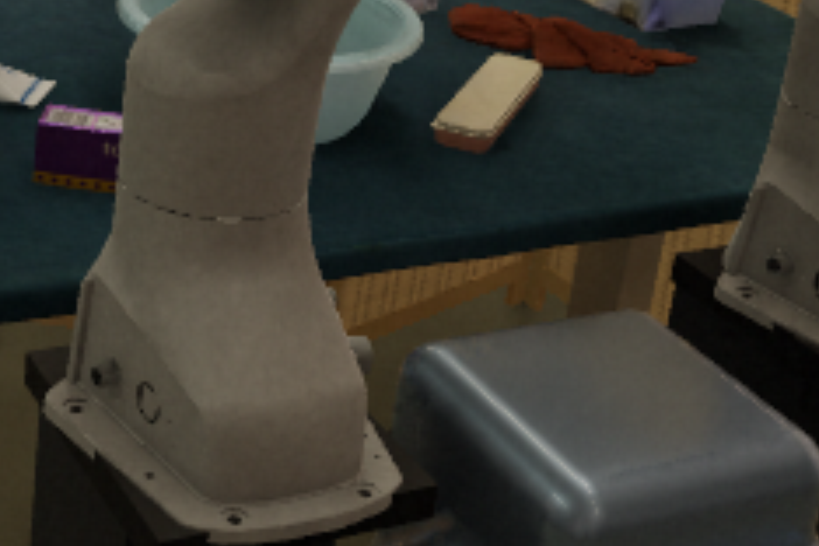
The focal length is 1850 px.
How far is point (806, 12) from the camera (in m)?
1.260
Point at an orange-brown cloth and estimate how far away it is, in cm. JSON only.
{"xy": [607, 50], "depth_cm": 176.5}
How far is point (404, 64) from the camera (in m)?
1.722
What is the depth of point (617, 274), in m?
1.945
